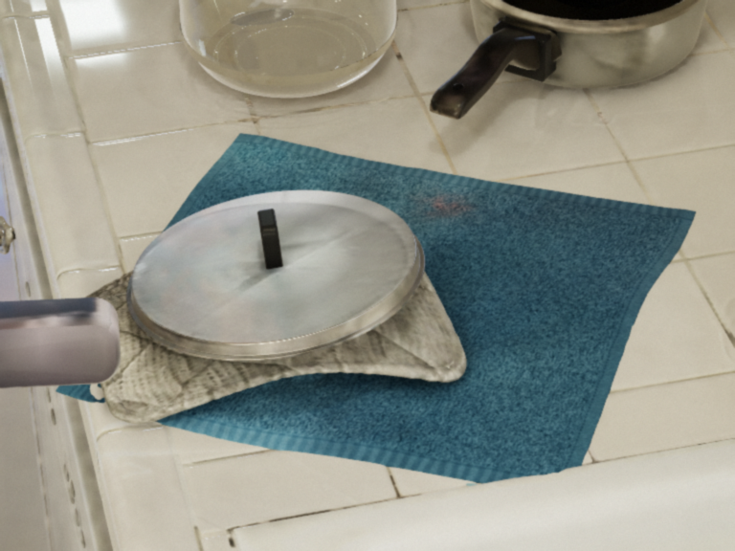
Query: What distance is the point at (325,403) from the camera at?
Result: 1.43 m
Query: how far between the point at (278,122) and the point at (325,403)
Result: 0.30 m
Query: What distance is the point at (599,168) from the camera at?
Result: 1.61 m
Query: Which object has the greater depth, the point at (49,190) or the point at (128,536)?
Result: the point at (49,190)
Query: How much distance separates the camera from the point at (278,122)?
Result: 1.66 m
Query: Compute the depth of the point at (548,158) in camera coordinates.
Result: 1.62 m
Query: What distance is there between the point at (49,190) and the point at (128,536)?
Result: 0.33 m
